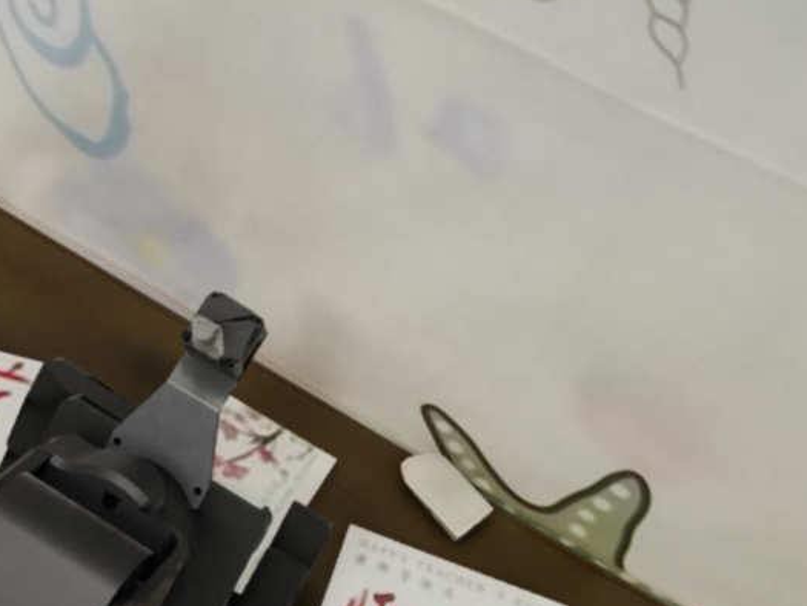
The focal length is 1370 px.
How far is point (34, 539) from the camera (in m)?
0.476
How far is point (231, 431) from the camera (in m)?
0.694
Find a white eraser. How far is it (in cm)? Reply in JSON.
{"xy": [425, 482], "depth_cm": 67.9}
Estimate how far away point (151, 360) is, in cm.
71.7
